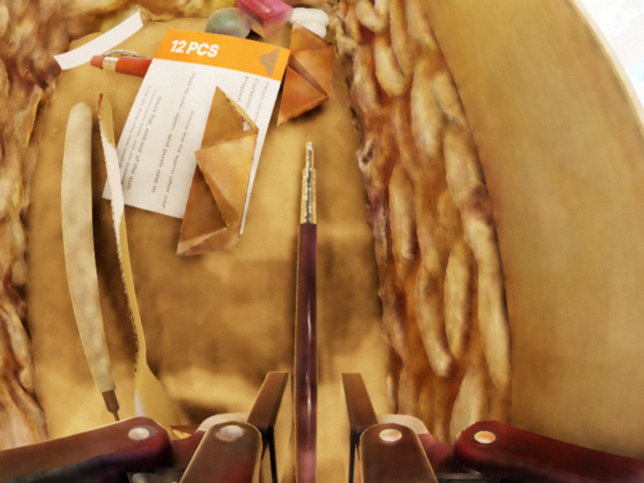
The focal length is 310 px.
Q1. Vertical misalignment, gripper frame, to the grey-green stone: how much and which way?
A1. up by 158 millimetres

Q2. How far is it from the fingertips to the folded brown paper at (209, 222)?
A2. about 73 millimetres

Q3. If the end effector travels 30 millimetres straight along where it's pointed, does it stop short of the grey-green stone? True or false?
A3. false

Q4. Still short of point (380, 320) after the jaws advance 55 millimetres straight ahead? True or false?
A4. false

Q5. How far apart sideways are the gripper tips and point (380, 320), and in what direction?
A5. right by 27 millimetres

